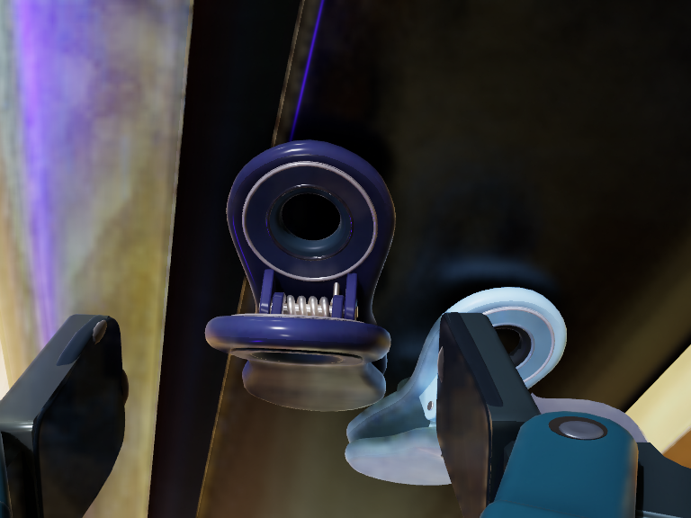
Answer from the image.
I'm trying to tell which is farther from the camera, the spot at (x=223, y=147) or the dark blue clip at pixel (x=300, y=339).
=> I think the spot at (x=223, y=147).
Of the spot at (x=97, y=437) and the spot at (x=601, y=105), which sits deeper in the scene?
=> Farther: the spot at (x=601, y=105)
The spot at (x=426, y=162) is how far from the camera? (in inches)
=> 6.4 in from the camera.
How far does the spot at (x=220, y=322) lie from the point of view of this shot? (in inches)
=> It's 5.5 in away.
